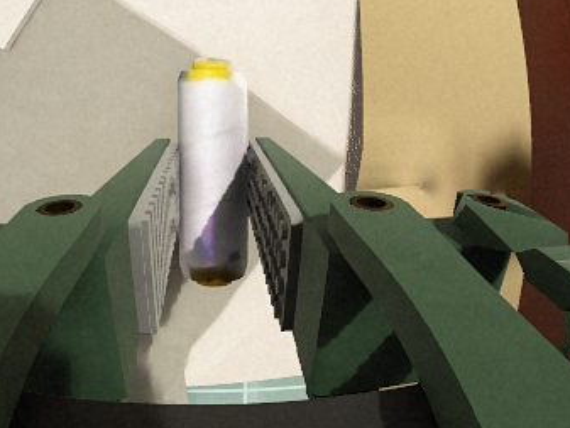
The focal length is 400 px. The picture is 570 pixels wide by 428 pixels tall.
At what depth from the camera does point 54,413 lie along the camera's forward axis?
0.069ft

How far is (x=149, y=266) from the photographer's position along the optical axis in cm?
5.9

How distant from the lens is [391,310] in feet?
0.109

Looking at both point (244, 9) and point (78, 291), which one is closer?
point (78, 291)

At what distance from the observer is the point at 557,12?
862 mm

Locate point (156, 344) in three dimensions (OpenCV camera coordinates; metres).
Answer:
(-0.060, 0.064, 0.179)

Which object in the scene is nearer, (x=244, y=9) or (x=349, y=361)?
(x=349, y=361)

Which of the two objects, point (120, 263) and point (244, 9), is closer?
point (120, 263)

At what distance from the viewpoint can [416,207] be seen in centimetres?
109.5

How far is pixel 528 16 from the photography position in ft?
3.222

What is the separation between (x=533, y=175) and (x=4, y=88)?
4.316 feet

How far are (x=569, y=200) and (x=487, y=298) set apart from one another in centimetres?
121.5

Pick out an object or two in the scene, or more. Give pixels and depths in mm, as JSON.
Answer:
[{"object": "white thread spool", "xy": [198, 107], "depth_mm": 108}]

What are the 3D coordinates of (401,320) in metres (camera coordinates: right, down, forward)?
(0.010, 0.009, 0.031)

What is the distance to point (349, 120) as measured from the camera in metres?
0.181

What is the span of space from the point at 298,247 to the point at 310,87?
0.130 meters

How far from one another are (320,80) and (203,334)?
0.432ft

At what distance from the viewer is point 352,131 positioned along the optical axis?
0.182 meters
